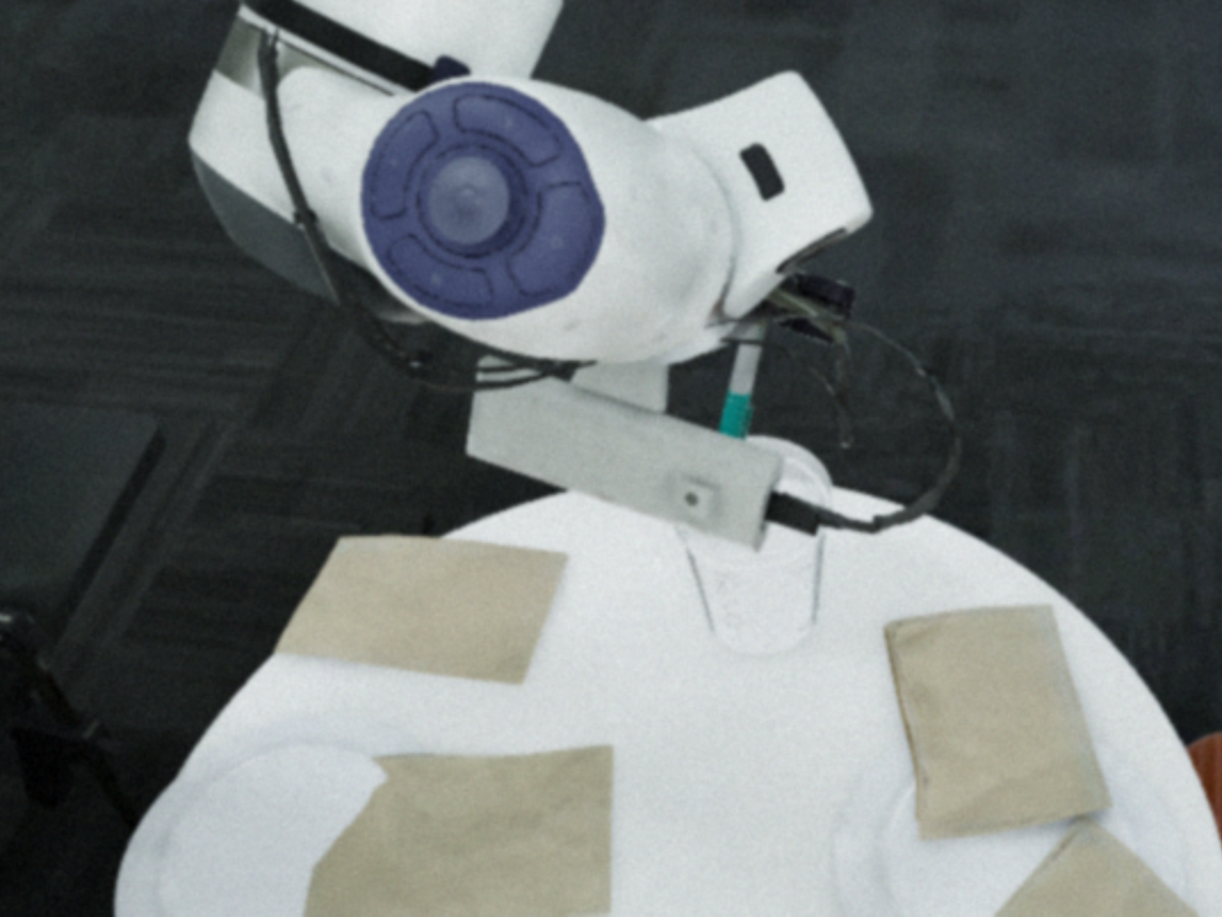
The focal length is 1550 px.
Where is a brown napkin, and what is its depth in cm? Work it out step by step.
Location: (979, 735)
Endpoints: (905, 733), (1080, 703)
Size in the image = √((1080 − 905)² + (733 − 703)²) = 178 px
Physical size ≈ 10.3 cm
Distance = focal length × physical size ÷ size in the image = 1550 × 10.3 ÷ 178 = 89.7 cm
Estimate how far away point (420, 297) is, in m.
0.455
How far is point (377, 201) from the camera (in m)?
0.451
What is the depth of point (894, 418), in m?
2.088
